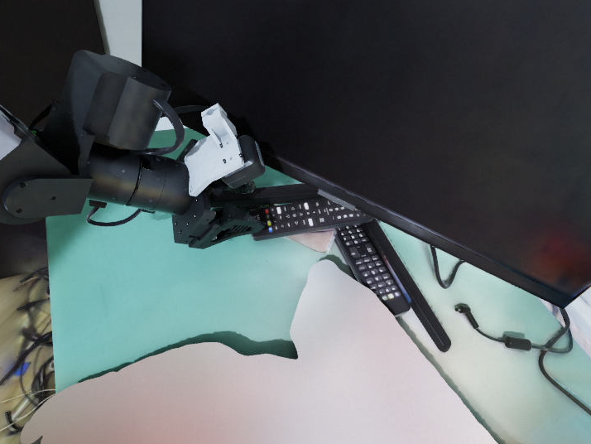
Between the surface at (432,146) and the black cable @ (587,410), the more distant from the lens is the black cable @ (587,410).
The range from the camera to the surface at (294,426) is 33cm.
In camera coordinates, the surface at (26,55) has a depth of 69cm.
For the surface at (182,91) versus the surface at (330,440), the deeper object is the surface at (182,91).
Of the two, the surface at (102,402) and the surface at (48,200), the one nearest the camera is the surface at (48,200).
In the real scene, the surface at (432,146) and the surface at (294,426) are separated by 29cm, point to point.
